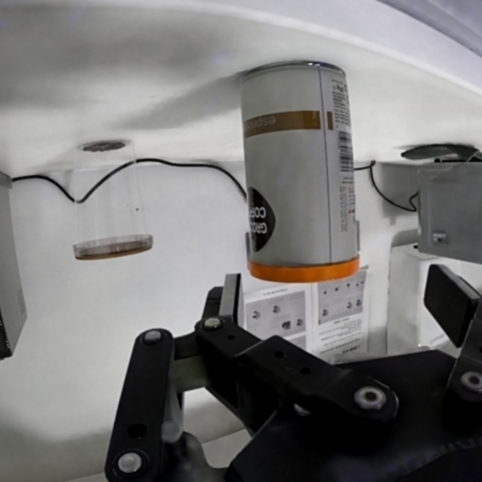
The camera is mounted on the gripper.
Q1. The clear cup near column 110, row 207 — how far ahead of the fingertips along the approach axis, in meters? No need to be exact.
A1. 0.22m

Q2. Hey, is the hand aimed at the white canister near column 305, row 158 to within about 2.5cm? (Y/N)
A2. N

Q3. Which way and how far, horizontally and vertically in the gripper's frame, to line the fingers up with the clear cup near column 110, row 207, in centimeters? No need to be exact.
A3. Left: 20cm, then down: 2cm

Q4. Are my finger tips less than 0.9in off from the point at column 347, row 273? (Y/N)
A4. N

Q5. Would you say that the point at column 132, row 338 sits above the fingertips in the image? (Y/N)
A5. N

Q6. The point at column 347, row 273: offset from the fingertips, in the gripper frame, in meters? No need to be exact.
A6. Right: 0.02m, then down: 0.02m, then forward: 0.04m

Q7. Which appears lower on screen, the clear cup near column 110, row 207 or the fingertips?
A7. The fingertips

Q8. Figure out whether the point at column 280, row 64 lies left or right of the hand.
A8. Left

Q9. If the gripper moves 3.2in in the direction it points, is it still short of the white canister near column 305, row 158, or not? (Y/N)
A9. N

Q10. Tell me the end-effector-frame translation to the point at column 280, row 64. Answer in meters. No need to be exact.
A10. Left: 0.02m, then up: 0.10m, then forward: 0.07m

